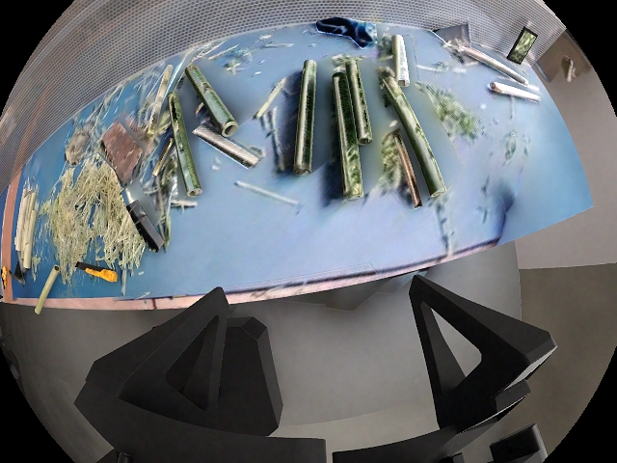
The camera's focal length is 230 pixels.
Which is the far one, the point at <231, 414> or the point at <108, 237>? the point at <231, 414>
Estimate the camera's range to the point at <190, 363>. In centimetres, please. 82.7 cm
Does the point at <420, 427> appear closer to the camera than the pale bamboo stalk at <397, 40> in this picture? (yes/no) no
